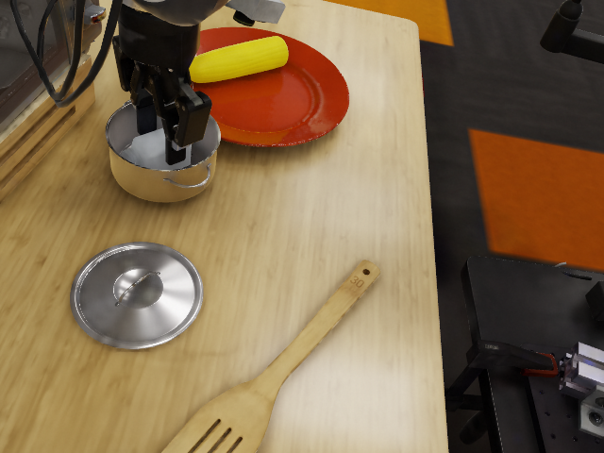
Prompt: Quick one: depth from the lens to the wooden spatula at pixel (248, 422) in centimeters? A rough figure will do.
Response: Approximately 49 cm.

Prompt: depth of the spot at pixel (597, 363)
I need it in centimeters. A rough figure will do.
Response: Close to 66 cm.

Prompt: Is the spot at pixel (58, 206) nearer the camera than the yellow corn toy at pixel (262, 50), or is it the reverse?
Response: I'd say the spot at pixel (58, 206).

